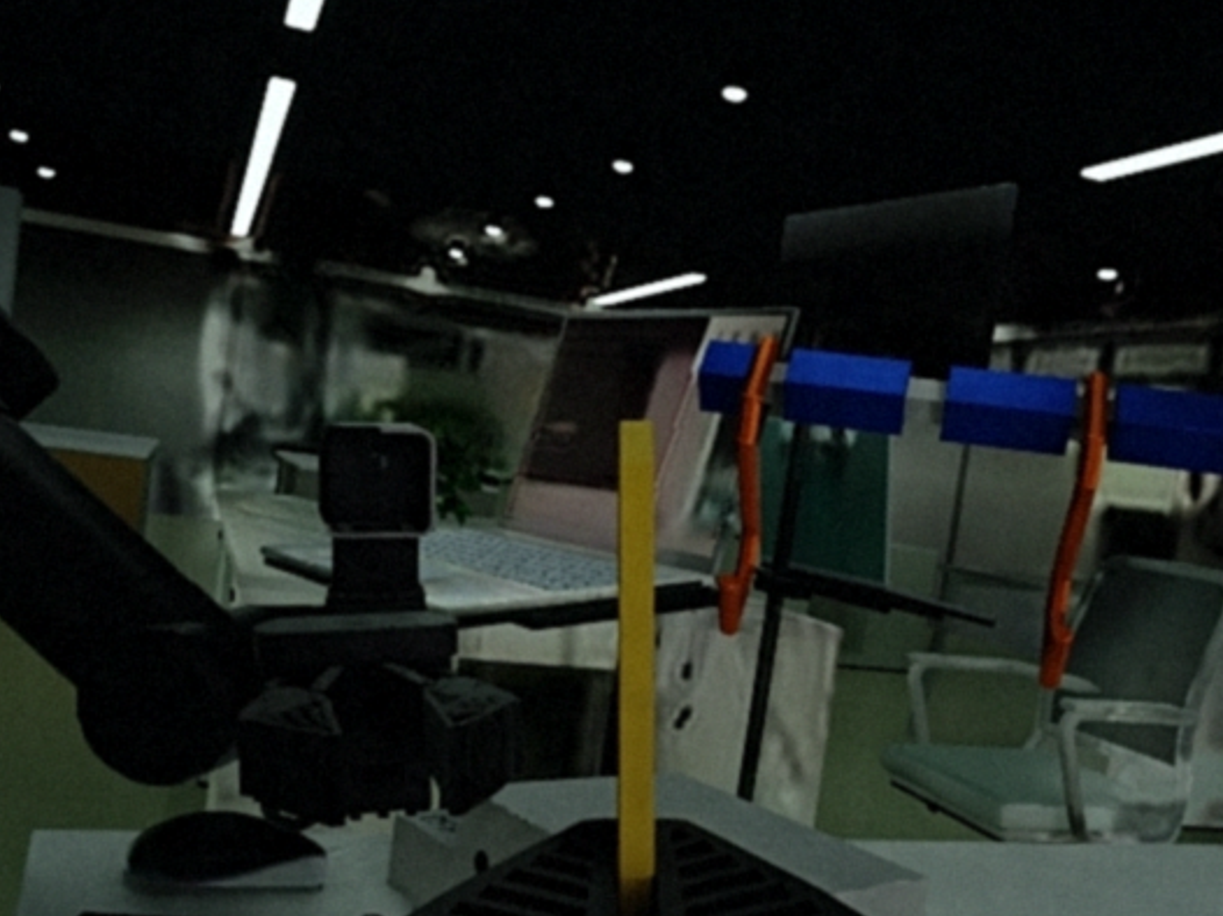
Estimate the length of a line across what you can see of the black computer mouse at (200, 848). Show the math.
Actual size ~ 10.7 cm
Edges: (128, 848), (323, 848)
Size in pixels = 323 - 128 = 195 px
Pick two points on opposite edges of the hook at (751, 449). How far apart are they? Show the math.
Actual size ~ 9.8 cm
Edges: (730, 636), (765, 337)
Size in pixels = sqrt((765 - 730)**2 + (636 - 337)**2) = 301 px
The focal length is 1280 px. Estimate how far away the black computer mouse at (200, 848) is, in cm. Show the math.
Depth = focal length * actual size / size in pixels = 1280 * 10.7 / 195 = 70.2 cm
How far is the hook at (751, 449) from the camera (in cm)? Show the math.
Depth = focal length * actual size / size in pixels = 1280 * 9.8 / 301 = 41.7 cm
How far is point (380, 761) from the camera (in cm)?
50.3
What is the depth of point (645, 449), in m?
0.14
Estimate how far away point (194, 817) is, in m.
0.73
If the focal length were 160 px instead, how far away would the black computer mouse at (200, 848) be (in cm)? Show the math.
Depth = focal length * actual size / size in pixels = 160 * 10.7 / 195 = 8.8 cm
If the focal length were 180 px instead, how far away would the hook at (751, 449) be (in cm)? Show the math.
Depth = focal length * actual size / size in pixels = 180 * 9.8 / 301 = 5.9 cm
